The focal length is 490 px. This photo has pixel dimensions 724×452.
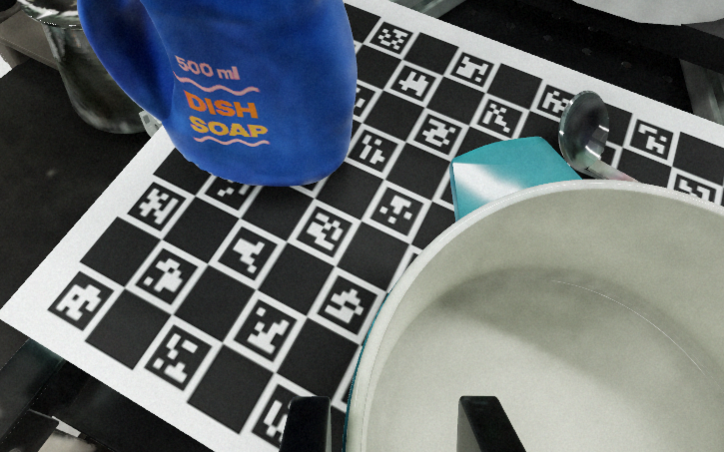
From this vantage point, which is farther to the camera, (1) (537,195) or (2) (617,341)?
(2) (617,341)

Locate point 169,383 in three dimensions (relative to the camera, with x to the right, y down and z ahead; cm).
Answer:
(-6.1, 4.9, 15.7)

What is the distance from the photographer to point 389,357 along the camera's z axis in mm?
154

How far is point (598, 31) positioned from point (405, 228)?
0.769 feet

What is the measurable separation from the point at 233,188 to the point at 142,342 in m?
0.062

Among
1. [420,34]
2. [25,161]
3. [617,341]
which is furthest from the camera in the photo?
[25,161]

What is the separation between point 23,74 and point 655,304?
33.4 centimetres

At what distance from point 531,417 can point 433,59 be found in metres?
0.150

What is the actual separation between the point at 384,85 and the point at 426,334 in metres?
0.110

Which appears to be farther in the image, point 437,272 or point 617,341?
point 617,341

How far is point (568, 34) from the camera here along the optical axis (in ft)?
1.028

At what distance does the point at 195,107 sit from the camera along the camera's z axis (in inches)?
5.68

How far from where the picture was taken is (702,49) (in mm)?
245

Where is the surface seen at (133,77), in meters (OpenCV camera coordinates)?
(-0.067, -0.044, 0.140)

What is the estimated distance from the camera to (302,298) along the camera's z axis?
17.0 cm

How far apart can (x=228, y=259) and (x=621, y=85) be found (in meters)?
0.256

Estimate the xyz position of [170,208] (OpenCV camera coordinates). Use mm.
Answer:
(-72, -7, 182)

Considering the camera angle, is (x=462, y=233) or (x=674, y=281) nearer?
(x=462, y=233)

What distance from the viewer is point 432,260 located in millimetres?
114

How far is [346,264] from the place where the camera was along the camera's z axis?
6.91 inches

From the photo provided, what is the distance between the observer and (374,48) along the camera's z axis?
22.0cm

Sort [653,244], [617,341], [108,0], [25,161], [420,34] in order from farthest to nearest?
[25,161] → [420,34] → [617,341] → [653,244] → [108,0]

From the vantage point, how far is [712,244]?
5.05 inches
